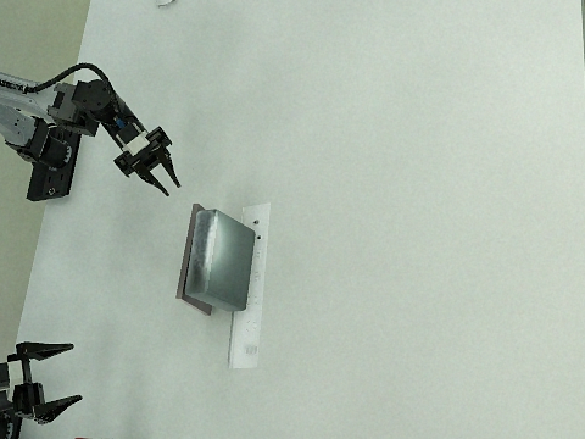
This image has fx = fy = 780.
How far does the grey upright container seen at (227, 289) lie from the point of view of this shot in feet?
4.5
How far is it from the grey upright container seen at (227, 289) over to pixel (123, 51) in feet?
2.5
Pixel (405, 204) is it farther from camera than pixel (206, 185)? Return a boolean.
false
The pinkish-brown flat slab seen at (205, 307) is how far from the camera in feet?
4.7
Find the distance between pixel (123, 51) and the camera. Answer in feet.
6.1
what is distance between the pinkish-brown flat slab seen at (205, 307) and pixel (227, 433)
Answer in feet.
0.8
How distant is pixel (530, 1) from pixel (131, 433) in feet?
3.5
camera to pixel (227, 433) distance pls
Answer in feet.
4.4
